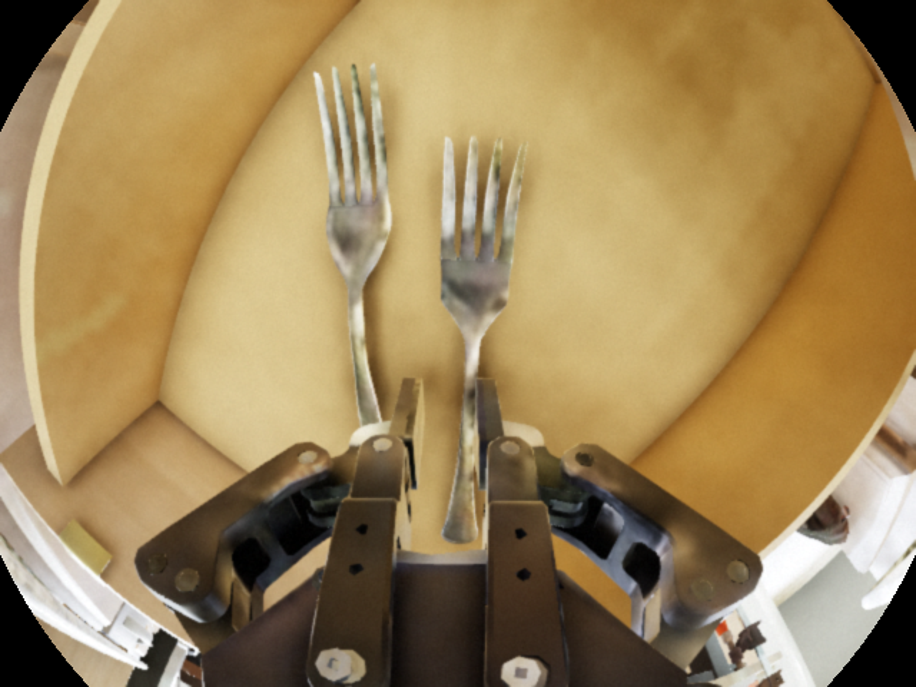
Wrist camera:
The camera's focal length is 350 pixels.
For the jaws to reach the spot at x=434, y=139, they need to travel 5 mm left, 96 mm up and 16 mm forward.
The up/down offset of the spot at x=643, y=315 from the tool axis, in the gripper's own frame, is 30 mm up.
The side offset from the fingertips to the spot at x=659, y=295 works out to 88 mm right.
The up/down offset of the spot at x=659, y=295 from the tool axis, in the gripper's own frame, is 40 mm up.
The left-right offset of the spot at x=643, y=315 with respect to the end effector is 82 mm right.
For the fingertips to be even with the spot at x=659, y=295, the arm must advance 14 mm.
